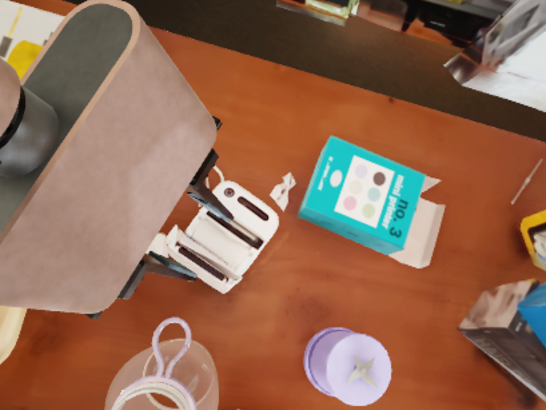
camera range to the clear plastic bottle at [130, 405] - 31.6 cm
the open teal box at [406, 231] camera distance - 43.3 cm
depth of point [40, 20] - 45.7 cm
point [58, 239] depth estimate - 17.3 cm
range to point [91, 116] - 16.4 cm
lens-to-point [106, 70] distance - 16.9 cm
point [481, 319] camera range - 42.3 cm
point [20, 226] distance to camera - 15.6 cm
